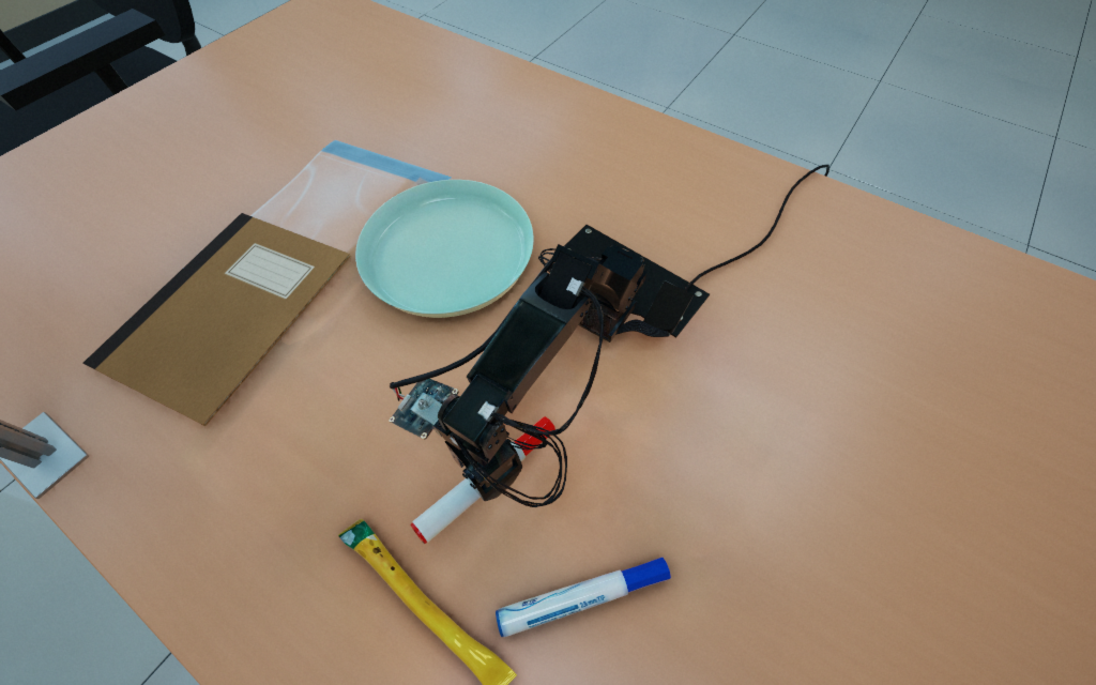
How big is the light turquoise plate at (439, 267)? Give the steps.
Physical span ~ 18.3 cm
Opposite edges: (356, 248), (532, 248)
Span in the image = 532 - 356 = 176 px
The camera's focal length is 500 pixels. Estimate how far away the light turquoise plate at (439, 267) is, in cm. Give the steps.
Distance from the camera = focal length * physical span / span in the image = 500 * 18.3 / 176 = 52.0 cm
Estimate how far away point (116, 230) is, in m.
0.560
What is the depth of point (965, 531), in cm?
38.8
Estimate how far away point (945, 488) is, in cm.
40.5
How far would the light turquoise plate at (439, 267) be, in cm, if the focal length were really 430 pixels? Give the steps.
Distance from the camera = focal length * physical span / span in the image = 430 * 18.3 / 176 = 44.7 cm
